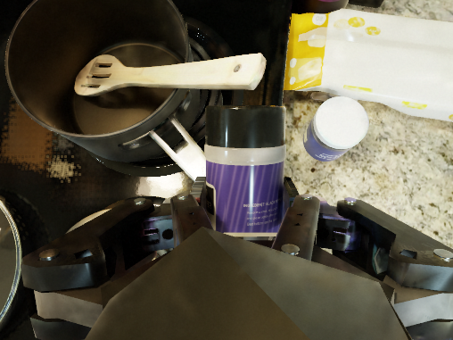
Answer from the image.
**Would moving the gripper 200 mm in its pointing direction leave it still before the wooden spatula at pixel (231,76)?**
No

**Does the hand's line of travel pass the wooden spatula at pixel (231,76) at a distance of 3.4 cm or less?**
No

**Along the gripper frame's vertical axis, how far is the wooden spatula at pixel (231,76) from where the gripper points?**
69 mm up

